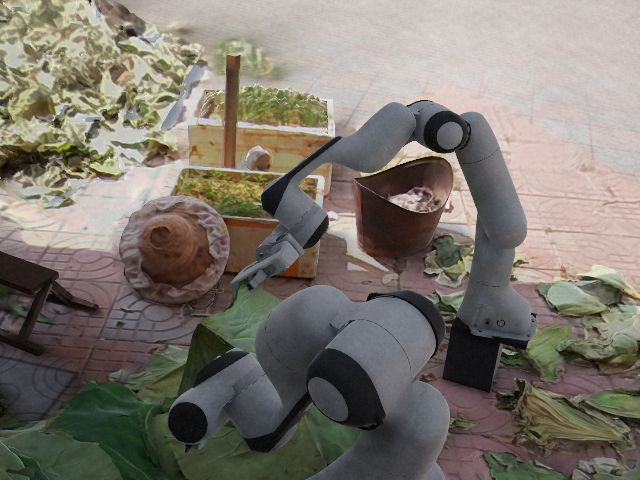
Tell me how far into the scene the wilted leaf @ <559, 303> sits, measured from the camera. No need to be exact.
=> 2.8 m
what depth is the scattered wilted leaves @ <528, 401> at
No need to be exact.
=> 2.2 m
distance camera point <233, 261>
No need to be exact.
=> 2.8 m
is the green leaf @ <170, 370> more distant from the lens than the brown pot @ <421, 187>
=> no
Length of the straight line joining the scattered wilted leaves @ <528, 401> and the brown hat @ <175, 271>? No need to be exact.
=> 1.1 m
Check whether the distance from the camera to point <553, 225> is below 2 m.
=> no
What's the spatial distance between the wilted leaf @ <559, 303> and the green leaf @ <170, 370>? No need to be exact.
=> 1.3 m
